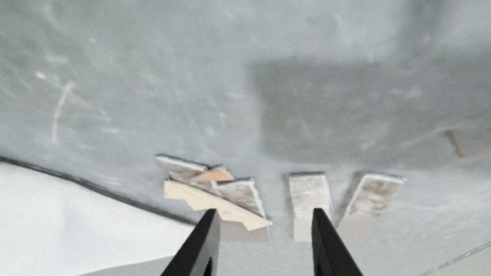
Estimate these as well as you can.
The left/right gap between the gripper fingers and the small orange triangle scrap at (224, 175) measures 0.027 meters to the left.
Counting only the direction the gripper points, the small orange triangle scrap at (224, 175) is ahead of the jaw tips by 0.059 meters.
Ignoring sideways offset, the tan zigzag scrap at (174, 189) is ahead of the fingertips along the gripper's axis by 0.063 meters.
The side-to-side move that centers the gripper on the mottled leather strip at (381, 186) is 0.066 meters to the right.
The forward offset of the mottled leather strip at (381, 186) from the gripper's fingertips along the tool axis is 0.050 meters.
